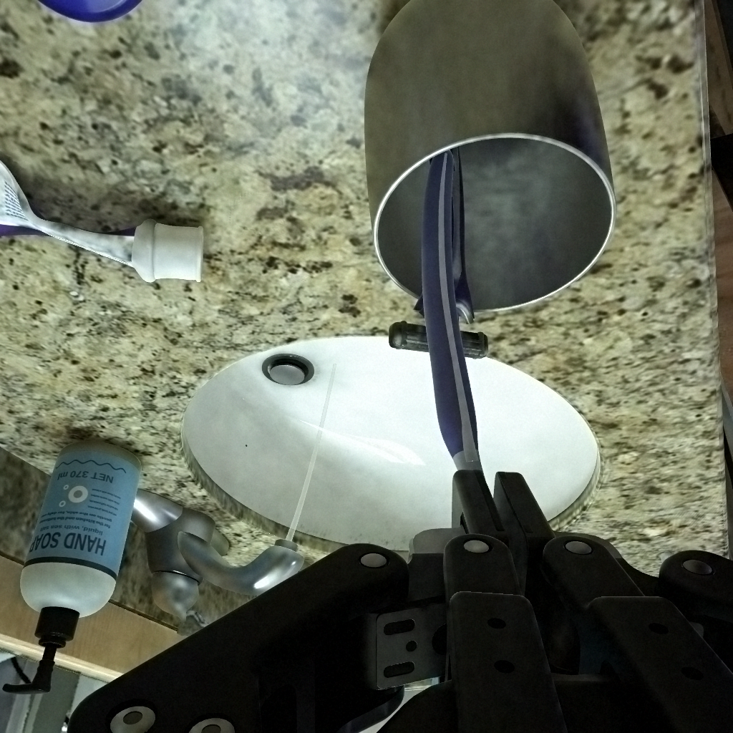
- The tap at 182,530 farther than pixel 500,93 by? Use cm. Reply in plain English.
- Roughly 45.4 centimeters farther from the camera.
- Camera-to-toothbrush at 448,358 range? Use cm. Reply in plain English.
- The camera is 19.1 centimeters from the toothbrush at 448,358.
- What distance separates the toothpaste tube at 117,242 from the camera? Use cm. Reply in plain English.
- I'd estimate 34.5 centimeters.
- In terms of depth, which comes first from the camera: pixel 200,726 or pixel 562,120? Reply in plain English.
- Pixel 200,726, by the look of it.
- Along the viewing direction, how far away is the sink drain stopper at 285,369? Use cm. Reply in plain English.
- 73.5 centimeters or so.
- what is distance between the toothbrush at 448,358 and the sink drain stopper at 285,369
Use cm. Reply in plain English.
- Estimated: 55.4 centimeters.
